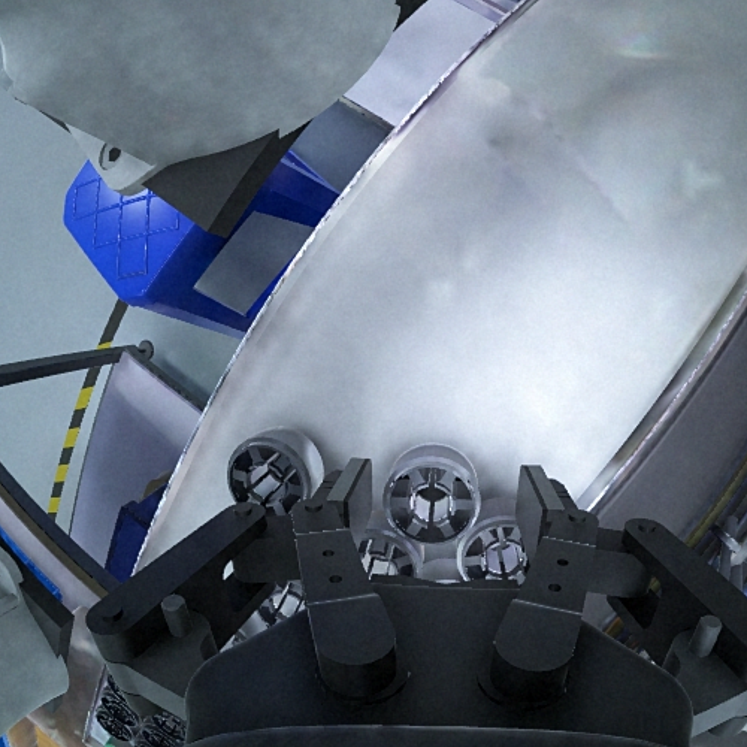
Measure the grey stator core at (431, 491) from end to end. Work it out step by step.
Real size: about 3.8 cm
Edge pixels: (431, 444), (431, 545)
Size in the image = 545 - 444 = 101 px
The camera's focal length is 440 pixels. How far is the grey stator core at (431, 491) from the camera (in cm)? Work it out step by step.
Distance from the camera = focal length * real size / size in the image = 440 * 3.8 / 101 = 16.6 cm
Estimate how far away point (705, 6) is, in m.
0.127
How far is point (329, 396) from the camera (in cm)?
17.2
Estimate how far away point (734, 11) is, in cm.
12.6
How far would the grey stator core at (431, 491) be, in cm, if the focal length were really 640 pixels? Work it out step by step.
Distance from the camera = focal length * real size / size in the image = 640 * 3.8 / 101 = 24.1 cm
